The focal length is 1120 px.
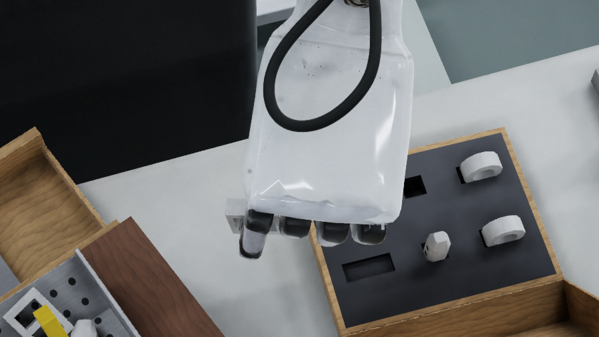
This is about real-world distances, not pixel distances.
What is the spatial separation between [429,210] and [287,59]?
242mm

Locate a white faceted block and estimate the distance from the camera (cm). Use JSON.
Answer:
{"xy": [438, 244], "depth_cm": 71.4}

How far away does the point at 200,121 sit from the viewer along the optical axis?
110.8cm

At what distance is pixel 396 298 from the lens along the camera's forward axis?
0.722 meters

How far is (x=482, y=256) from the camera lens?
73.6cm

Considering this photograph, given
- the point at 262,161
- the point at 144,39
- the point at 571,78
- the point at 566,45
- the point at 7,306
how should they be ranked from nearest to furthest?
the point at 262,161 → the point at 7,306 → the point at 571,78 → the point at 144,39 → the point at 566,45

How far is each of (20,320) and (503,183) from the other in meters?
0.333

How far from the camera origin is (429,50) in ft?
5.580

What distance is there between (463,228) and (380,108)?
0.720ft

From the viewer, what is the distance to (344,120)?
1.792ft

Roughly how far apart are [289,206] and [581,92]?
340 millimetres

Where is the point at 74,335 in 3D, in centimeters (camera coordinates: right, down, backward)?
(-12.3, 9.2, -61.3)

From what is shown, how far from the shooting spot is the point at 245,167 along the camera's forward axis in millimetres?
556

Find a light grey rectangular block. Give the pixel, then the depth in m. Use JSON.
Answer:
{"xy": [18, 327], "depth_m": 0.607}

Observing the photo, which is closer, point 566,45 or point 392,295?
point 392,295

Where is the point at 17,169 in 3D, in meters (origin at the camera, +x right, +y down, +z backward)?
(-0.191, 0.001, -0.759)

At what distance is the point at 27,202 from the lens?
0.753 meters

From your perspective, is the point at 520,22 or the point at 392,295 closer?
the point at 392,295

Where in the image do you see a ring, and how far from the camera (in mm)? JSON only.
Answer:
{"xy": [492, 231], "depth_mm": 728}

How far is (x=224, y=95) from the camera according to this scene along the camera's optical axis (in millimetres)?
1076
